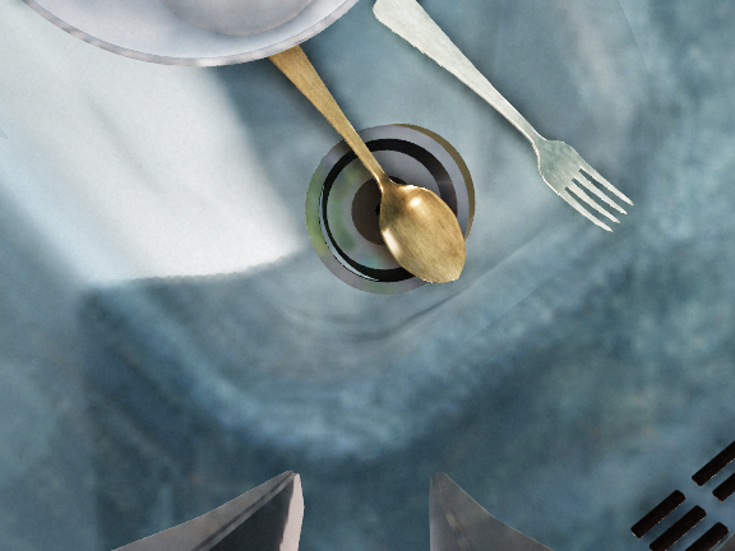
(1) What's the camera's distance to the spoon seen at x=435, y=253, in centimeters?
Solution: 32.4
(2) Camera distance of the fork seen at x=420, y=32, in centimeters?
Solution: 29.7
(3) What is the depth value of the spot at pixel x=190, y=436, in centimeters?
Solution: 26.9
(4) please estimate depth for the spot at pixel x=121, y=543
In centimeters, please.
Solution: 18.5
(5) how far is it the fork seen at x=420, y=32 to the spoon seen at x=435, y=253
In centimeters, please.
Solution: 11.4
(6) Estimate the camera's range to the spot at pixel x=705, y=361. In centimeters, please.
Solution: 24.0
